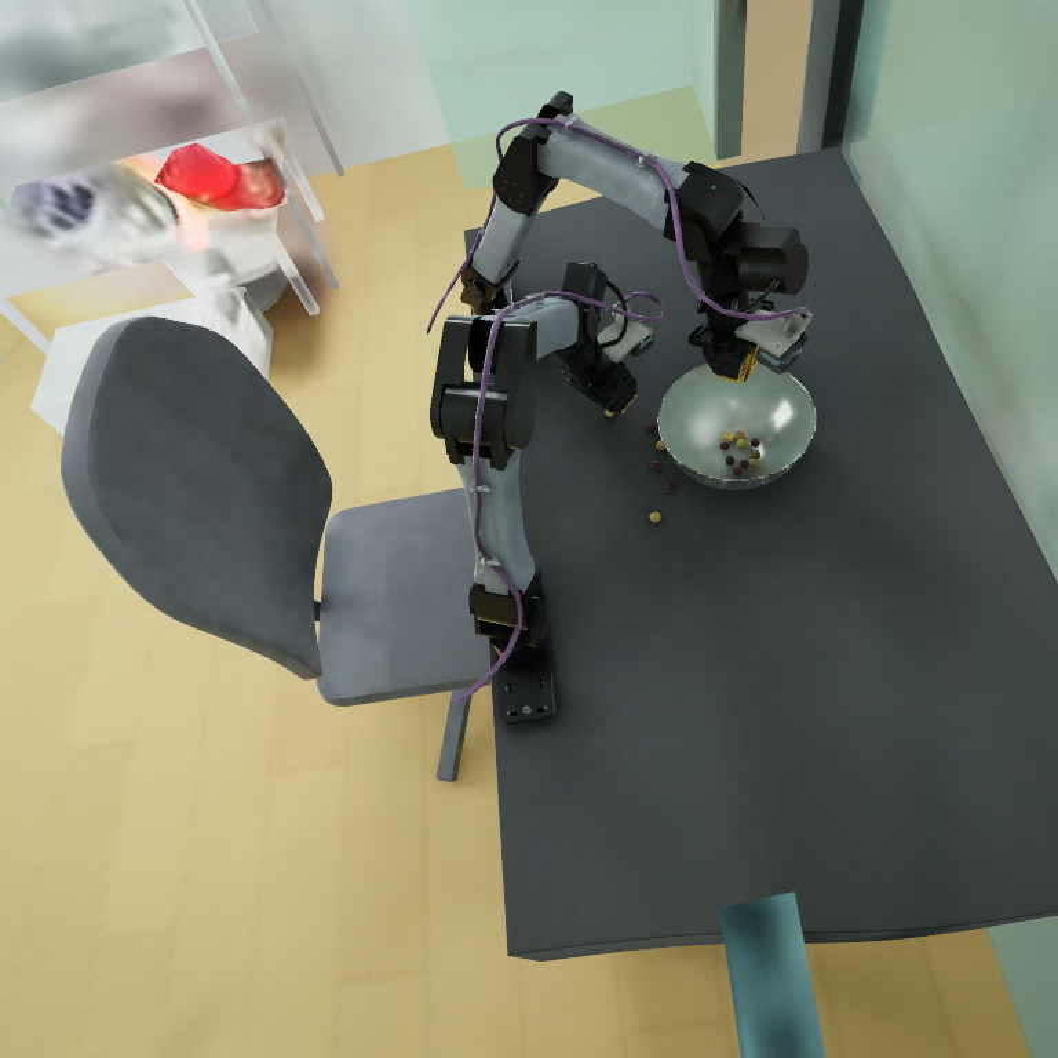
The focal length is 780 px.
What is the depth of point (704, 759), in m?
0.939
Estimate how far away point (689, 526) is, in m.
1.101
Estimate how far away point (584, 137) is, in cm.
91.3
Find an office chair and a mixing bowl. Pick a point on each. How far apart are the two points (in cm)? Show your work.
Office chair: pixel (166, 422), depth: about 110.8 cm
Mixing bowl: pixel (688, 430), depth: about 115.4 cm
Offset in the image plane: about 75.2 cm
Depth offset = 115.4 - 110.8 = 4.6 cm
Total distance = sqrt(offset in the image plane^2 + depth offset^2) = sqrt(75.2^2 + 4.6^2) = 75.3 cm
